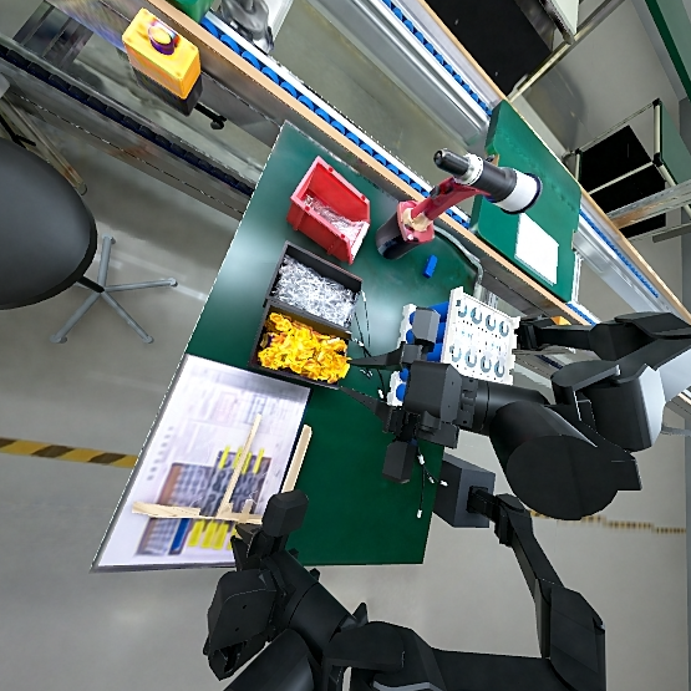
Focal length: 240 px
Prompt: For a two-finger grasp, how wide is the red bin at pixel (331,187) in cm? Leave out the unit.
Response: 15.7

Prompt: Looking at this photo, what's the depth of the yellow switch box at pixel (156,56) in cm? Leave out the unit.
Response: 35.8

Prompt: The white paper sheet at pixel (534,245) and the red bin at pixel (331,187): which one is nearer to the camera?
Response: red bin

